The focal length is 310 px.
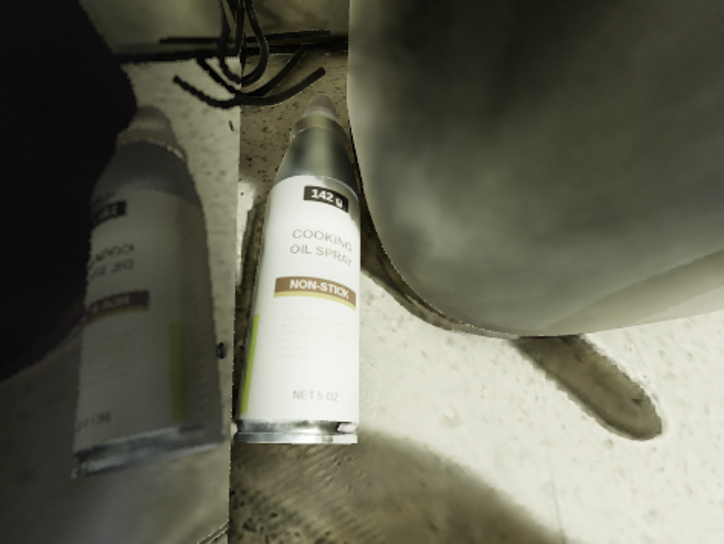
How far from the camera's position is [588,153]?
3.20 inches

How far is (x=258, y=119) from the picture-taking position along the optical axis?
0.862 feet

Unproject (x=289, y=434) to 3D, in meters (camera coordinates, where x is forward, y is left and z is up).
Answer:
(0.106, 0.026, -0.059)

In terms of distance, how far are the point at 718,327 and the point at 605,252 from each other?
0.165 metres

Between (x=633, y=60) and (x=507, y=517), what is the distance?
0.173 meters

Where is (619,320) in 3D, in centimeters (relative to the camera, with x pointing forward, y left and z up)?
(15.2, -12.2, -2.5)

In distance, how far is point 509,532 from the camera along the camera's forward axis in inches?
5.32

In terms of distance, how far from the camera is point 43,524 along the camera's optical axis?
0.153 feet

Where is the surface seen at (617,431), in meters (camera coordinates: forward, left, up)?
(0.159, -0.133, -0.085)

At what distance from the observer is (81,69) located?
0.250ft

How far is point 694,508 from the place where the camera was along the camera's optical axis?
0.471 feet

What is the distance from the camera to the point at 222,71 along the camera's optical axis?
19.7 cm

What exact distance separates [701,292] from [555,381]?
2.84 inches

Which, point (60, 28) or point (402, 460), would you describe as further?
point (402, 460)

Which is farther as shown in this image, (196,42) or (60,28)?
(196,42)

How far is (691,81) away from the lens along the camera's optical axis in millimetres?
65

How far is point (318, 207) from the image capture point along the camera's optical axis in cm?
15.5

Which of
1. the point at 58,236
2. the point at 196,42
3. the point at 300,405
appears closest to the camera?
the point at 58,236

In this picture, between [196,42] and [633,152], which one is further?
[196,42]

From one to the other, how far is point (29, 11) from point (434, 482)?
7.82 inches

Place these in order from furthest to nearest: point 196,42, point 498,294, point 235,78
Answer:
point 235,78 > point 196,42 > point 498,294

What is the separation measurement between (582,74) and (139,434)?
0.130 metres

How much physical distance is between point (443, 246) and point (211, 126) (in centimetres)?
12.8
